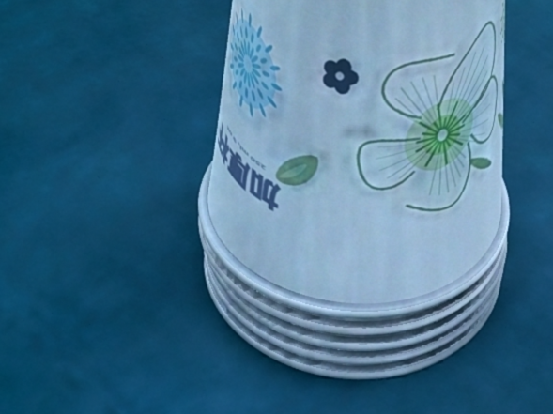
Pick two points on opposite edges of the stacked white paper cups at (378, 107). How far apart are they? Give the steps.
Real span ≈ 6.0 cm
Opposite edges: (219, 107), (503, 107)
Apparent span = 503 − 219 = 284 px
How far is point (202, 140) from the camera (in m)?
0.38
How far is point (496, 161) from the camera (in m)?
0.31
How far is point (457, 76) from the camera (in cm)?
27.8
